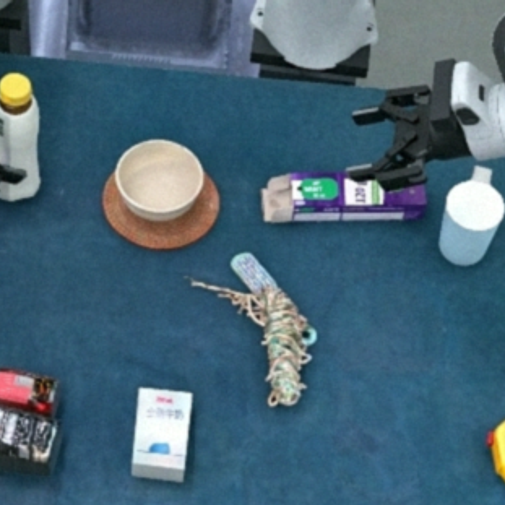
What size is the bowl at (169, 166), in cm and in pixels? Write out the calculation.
Actual size ≈ 11.6 cm
Opposite edges: (115, 180), (202, 180)
Apparent size = 202 - 115 = 87 px
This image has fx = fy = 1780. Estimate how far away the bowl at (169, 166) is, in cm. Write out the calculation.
Depth = focal length × actual size / apparent size = 1780 × 11.6 / 87 = 237.3 cm
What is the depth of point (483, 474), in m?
2.273
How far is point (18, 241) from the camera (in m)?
2.365
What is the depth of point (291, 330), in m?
2.310
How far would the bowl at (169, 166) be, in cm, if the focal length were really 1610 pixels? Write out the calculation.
Depth = focal length × actual size / apparent size = 1610 × 11.6 / 87 = 214.7 cm
